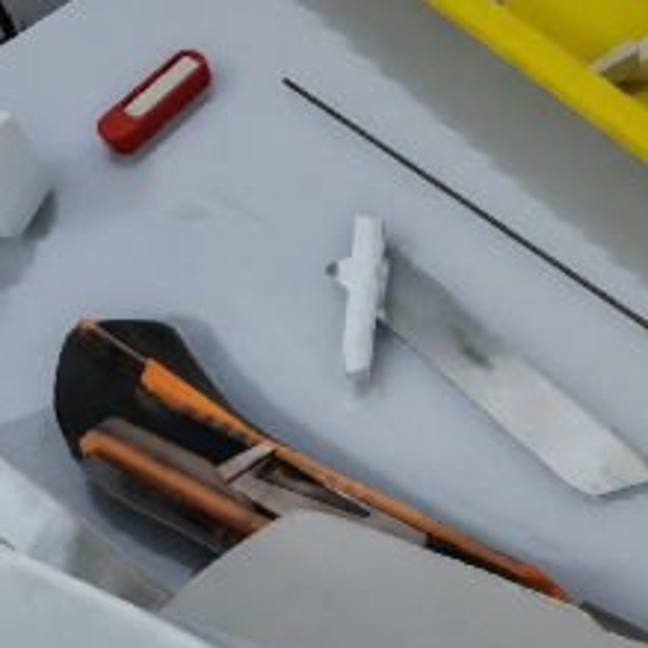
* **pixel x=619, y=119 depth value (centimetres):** 27.4
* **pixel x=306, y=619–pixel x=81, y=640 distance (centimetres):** 5.0
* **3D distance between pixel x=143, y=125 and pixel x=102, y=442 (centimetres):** 10.8
